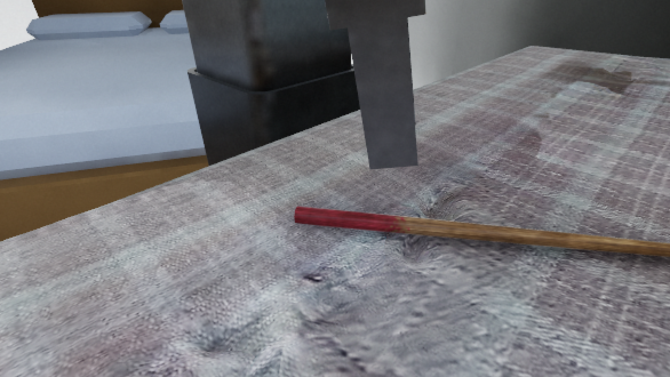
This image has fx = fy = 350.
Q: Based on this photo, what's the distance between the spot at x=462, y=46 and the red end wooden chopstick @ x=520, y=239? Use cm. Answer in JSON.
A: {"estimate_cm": 196.6}
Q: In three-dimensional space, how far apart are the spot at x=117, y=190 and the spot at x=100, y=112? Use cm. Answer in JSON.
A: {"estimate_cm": 23.7}
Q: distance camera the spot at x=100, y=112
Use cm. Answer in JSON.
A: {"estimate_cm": 103.6}
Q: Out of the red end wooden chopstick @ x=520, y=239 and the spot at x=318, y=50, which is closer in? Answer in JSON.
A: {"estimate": "red end wooden chopstick @ x=520, y=239"}
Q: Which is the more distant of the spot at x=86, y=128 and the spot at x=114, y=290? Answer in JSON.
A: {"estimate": "spot at x=86, y=128"}
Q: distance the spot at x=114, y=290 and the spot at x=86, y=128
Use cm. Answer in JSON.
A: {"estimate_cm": 112.8}
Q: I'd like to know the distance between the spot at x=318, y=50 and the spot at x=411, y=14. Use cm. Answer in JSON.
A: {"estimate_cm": 31.2}
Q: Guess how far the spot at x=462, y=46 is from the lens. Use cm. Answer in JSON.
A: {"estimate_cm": 183.7}
